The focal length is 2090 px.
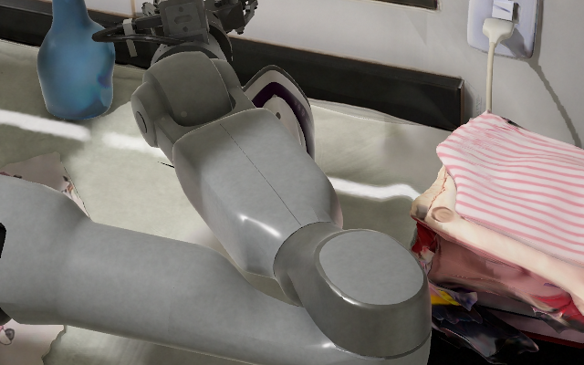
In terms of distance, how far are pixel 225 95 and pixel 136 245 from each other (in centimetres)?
25.5

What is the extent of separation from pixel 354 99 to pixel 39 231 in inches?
35.56

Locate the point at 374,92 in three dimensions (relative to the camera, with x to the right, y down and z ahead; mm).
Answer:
(100, -109, 2528)

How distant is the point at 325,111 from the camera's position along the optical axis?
8.411 ft

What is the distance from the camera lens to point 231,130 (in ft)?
6.057

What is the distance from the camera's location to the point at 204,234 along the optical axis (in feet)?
7.898

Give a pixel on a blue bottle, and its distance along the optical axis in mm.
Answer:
(79,64), 2500 mm

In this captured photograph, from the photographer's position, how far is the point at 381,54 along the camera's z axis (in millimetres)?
2508

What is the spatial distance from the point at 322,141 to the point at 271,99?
0.292m

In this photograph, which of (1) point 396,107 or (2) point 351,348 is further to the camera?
(1) point 396,107

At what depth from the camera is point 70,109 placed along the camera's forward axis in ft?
8.334

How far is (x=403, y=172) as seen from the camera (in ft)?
8.133

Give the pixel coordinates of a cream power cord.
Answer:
[505, 30]

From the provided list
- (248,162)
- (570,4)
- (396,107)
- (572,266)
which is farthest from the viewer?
(396,107)

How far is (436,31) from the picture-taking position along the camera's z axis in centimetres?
245.8

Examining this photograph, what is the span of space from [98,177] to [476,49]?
473 mm

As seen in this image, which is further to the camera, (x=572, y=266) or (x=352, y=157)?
(x=352, y=157)

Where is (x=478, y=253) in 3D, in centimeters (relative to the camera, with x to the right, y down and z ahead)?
(17.6, 6.7, 196.5)

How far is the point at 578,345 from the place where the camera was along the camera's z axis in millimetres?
2024
